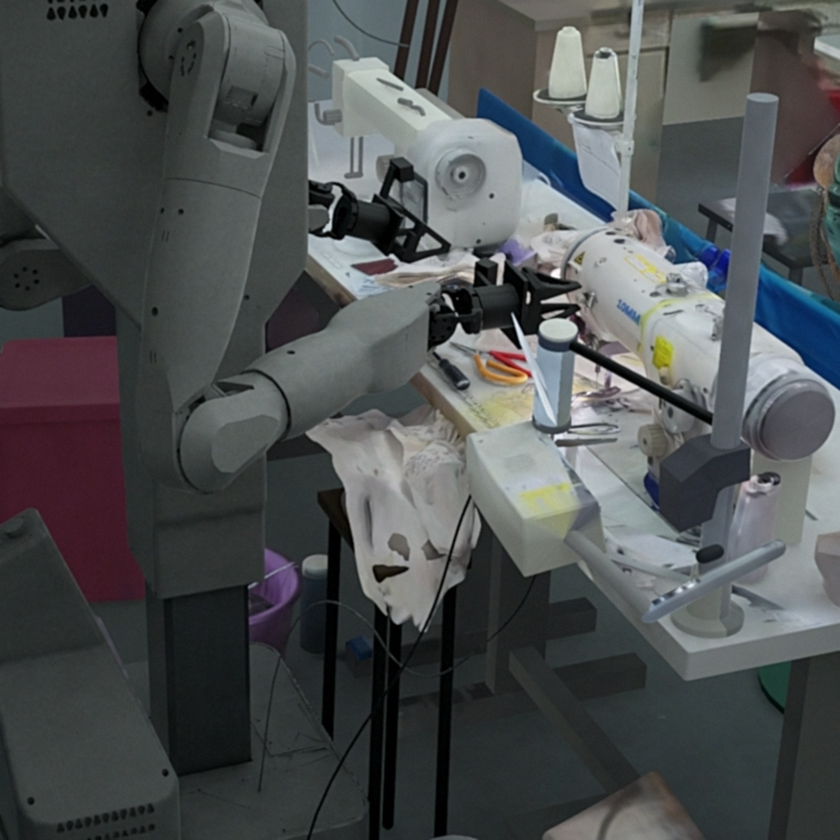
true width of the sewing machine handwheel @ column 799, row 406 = 0.10 m
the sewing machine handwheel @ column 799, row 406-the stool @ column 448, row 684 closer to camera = the sewing machine handwheel
